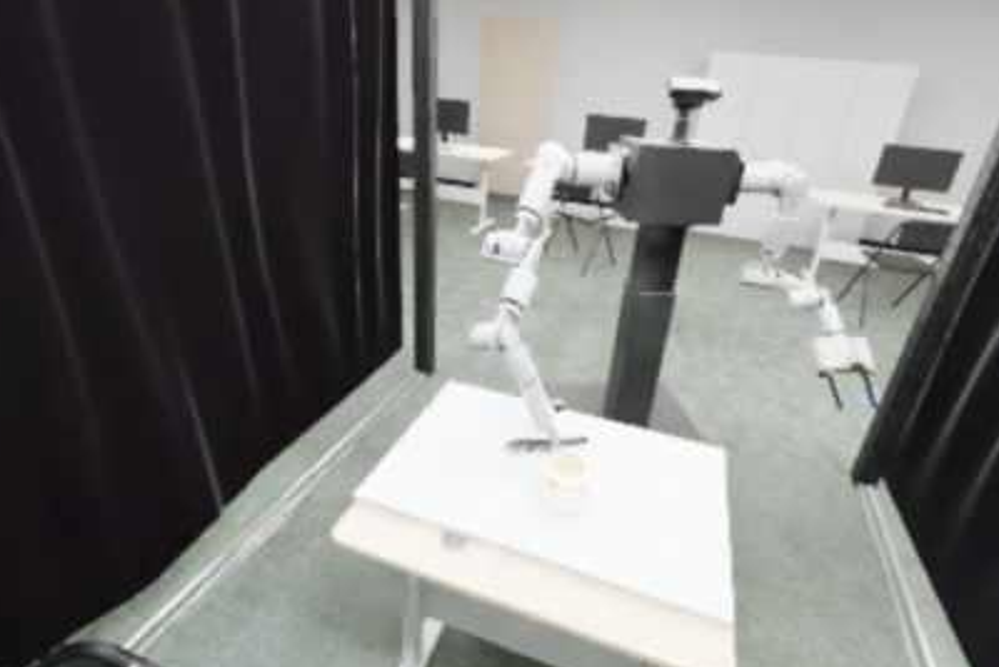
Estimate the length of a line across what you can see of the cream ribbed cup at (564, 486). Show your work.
Physical size: about 13.4 cm
Edges: (559, 513), (571, 452)
Apparent size = sqrt((571 - 559)^2 + (513 - 452)^2) = 62 px
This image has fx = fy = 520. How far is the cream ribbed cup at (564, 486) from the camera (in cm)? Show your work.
Distance from the camera = focal length * physical size / apparent size = 520 * 13.4 / 62 = 112.4 cm
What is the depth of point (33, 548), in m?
1.233
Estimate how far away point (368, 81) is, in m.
2.107
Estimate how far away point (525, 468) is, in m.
1.256
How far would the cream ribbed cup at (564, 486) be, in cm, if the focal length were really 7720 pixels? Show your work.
Distance from the camera = focal length * physical size / apparent size = 7720 * 13.4 / 62 = 1668.5 cm
